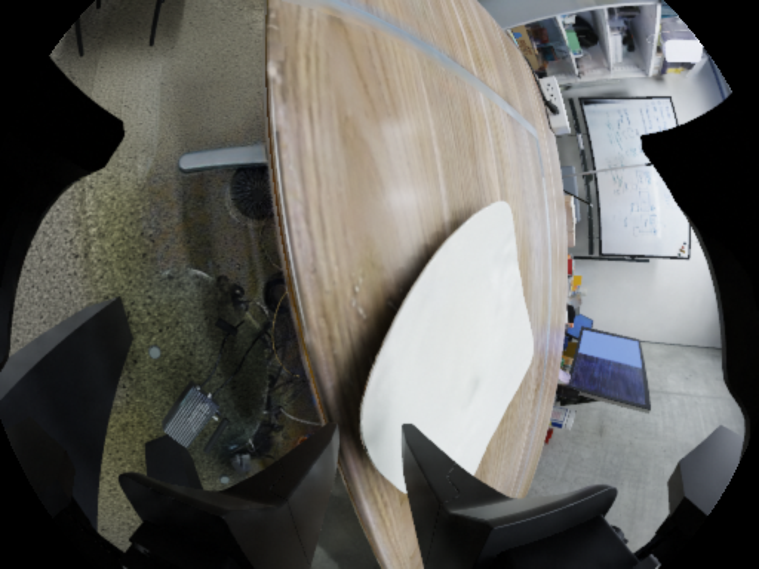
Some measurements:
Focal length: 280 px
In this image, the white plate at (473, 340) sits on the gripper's right.
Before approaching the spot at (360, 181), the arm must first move 0.005m to the left and 0.106m up.
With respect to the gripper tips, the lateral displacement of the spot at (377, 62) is 0.002m to the right.
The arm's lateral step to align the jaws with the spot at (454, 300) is 0.053m to the right.
